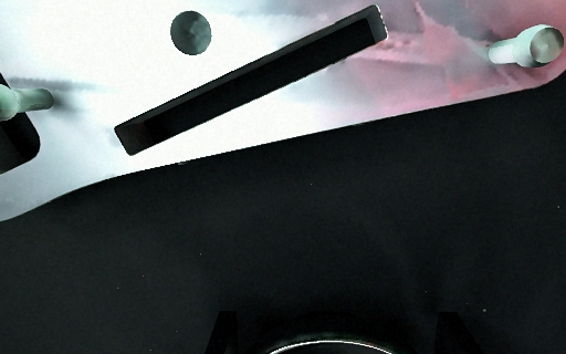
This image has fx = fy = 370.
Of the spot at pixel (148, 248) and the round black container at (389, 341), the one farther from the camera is the spot at pixel (148, 248).
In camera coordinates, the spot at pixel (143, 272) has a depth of 17.1 cm.
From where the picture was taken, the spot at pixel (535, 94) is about 13.9 cm away.
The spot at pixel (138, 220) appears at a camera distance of 16.5 cm.
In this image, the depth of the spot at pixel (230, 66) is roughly 12.3 cm.
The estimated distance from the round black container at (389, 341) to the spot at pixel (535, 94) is 10.9 cm.
